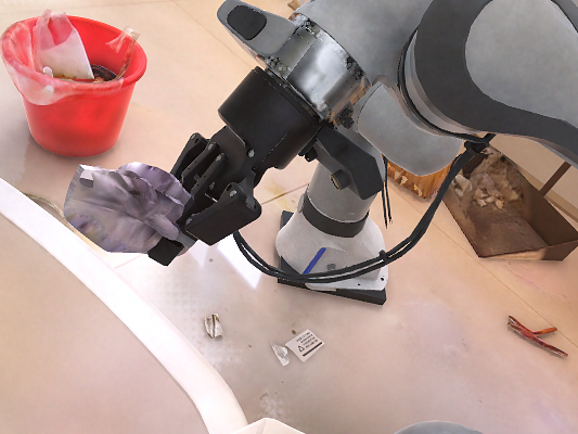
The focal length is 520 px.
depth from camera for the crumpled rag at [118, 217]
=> About 40.6 cm.
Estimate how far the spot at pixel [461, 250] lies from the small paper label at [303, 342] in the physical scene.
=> About 48.4 cm.
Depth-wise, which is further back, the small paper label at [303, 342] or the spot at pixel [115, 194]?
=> The small paper label at [303, 342].
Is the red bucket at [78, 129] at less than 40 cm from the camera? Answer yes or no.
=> No.
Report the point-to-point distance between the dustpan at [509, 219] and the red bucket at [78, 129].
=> About 99.9 cm.
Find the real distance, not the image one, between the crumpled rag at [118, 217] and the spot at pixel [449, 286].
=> About 79.9 cm.
